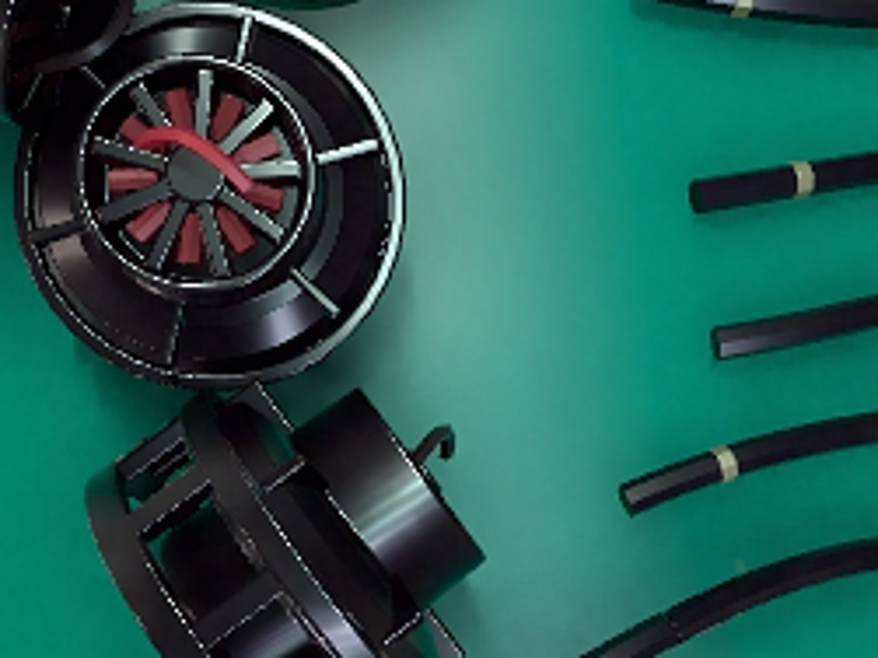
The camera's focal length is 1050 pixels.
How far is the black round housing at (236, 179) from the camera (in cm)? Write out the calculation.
Actual span ≈ 3.9 cm
Endpoints: (77, 338), (353, 63)
Span in the image = √((353 - 77)² + (338 - 63)²) = 390 px
Depth = focal length × actual span / span in the image = 1050 × 3.9 / 390 = 10.5 cm
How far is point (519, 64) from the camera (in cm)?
12.2
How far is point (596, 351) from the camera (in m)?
0.124
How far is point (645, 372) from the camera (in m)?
0.125
